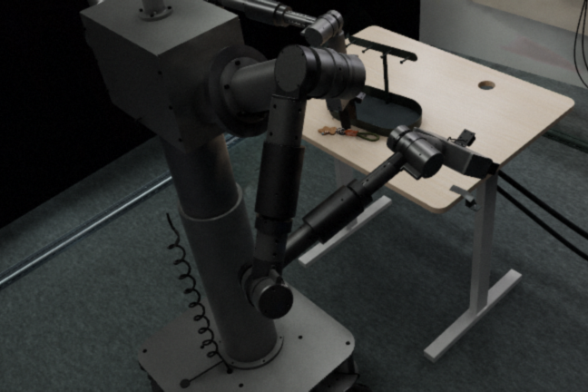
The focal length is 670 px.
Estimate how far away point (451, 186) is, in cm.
167.7
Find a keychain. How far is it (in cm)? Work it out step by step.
Pixel: (333, 132)
Opposite edges: (318, 129), (379, 137)
Span in pixels = sqrt((379 - 318)**2 + (137 - 129)**2) = 62 px
Real span ~ 17.9 cm
Depth = focal length * real span / span in pixels = 670 * 17.9 / 62 = 193.4 cm
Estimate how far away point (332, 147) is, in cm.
185.6
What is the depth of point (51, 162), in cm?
279.8
